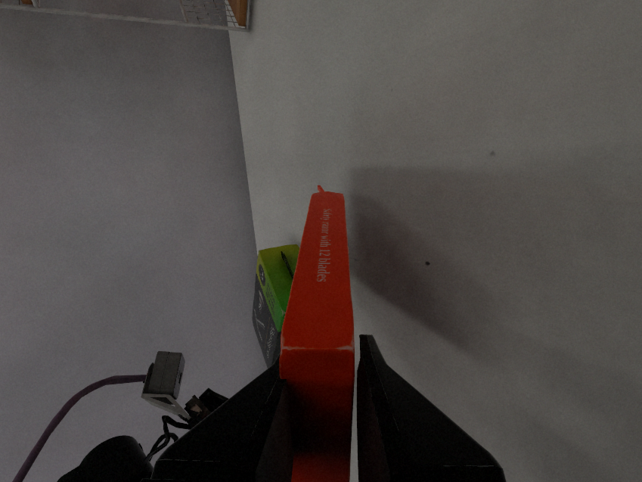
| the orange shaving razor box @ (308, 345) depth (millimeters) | 106 |
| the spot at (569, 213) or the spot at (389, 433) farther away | spot at (569, 213) |
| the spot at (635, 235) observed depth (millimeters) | 127 |
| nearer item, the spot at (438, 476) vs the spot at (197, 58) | spot at (438, 476) |
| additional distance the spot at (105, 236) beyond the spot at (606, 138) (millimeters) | 489 |
